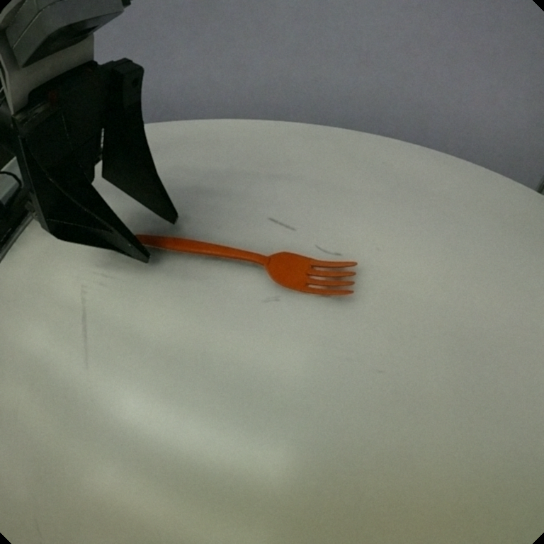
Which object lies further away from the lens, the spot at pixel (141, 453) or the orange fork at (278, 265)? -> orange fork at (278, 265)
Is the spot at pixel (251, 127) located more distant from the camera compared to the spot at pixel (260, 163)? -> Yes.
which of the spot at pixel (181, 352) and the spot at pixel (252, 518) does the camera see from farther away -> spot at pixel (181, 352)
